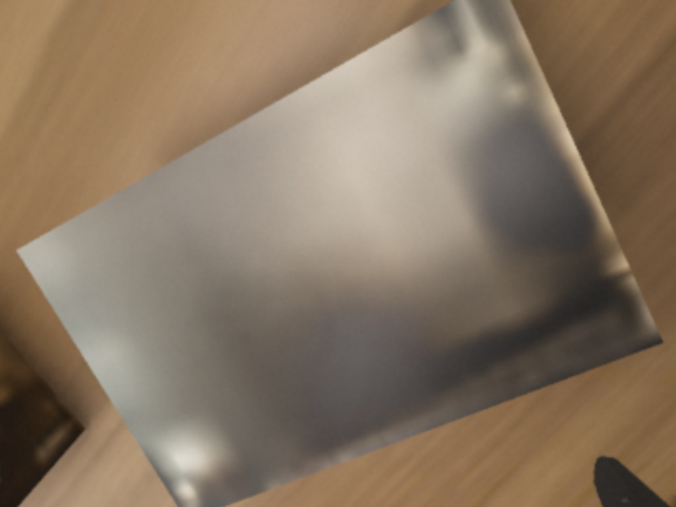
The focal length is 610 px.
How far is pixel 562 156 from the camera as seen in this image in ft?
0.463

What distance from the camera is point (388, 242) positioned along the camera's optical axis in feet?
0.499

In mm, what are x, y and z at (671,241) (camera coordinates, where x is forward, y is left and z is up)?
(235, -126, 5)

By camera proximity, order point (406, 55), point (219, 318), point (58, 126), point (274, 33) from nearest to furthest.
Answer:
point (406, 55) < point (219, 318) < point (274, 33) < point (58, 126)

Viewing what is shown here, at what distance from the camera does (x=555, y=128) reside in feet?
0.458

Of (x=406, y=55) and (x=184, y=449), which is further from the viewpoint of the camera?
(x=184, y=449)

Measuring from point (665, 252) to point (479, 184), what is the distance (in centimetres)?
13.0

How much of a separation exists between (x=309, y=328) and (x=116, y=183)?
139 mm

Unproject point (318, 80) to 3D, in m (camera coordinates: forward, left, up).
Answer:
(0.143, 0.005, 0.041)

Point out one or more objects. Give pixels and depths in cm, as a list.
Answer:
- box (358, 294): 15.7 cm

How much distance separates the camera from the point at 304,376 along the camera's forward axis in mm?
166

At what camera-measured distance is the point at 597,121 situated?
22.7cm

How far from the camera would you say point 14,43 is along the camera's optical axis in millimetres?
246

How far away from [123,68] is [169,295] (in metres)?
0.125

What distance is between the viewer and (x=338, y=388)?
0.543 ft

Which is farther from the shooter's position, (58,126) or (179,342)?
(58,126)

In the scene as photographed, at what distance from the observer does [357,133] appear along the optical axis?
146 millimetres
